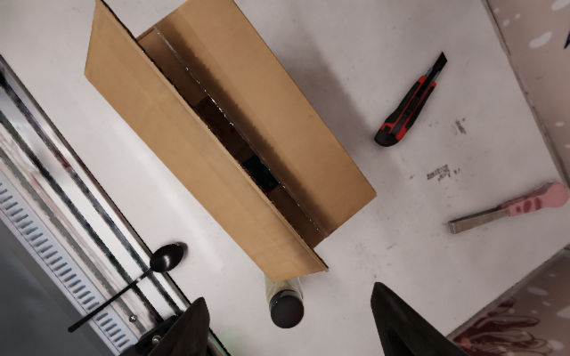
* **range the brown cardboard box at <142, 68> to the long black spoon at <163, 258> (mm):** 296
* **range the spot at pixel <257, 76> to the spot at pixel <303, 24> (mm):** 232
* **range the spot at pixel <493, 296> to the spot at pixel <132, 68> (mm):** 661
